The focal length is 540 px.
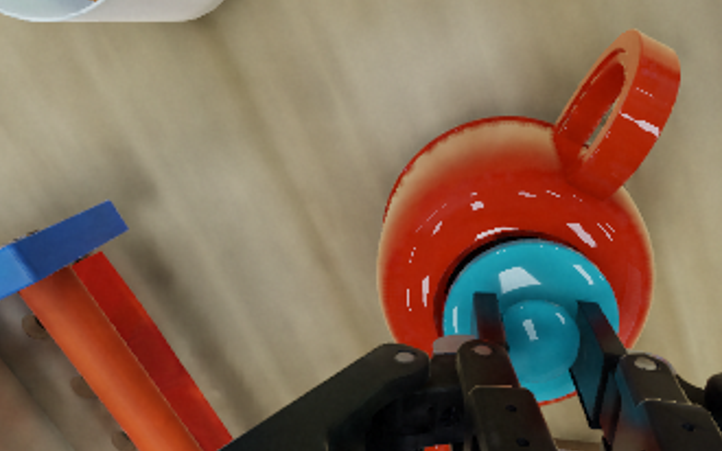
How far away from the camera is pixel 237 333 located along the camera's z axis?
295mm

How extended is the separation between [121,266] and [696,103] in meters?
0.285

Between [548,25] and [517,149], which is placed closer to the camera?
[517,149]

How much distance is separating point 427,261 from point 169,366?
0.193m

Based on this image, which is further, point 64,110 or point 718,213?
point 64,110

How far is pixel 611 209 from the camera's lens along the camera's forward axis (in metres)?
0.164

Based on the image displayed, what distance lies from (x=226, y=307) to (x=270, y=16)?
0.472 feet

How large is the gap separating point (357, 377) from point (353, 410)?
1.1 cm

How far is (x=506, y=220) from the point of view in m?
0.165

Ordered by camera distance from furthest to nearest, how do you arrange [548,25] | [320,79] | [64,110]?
[64,110]
[320,79]
[548,25]

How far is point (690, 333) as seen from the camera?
0.251 meters

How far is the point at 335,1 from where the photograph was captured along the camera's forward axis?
23.5 cm

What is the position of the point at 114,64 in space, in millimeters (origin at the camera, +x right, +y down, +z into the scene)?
(-107, -70, 261)

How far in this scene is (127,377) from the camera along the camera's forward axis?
0.763 feet

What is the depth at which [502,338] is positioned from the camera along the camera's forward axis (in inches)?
5.20

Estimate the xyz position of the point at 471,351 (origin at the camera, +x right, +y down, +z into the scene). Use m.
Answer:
(0.026, 0.029, 0.120)

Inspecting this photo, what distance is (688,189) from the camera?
9.12 inches

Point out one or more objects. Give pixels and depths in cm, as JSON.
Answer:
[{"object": "red kettle", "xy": [528, 193], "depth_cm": 16.4}]
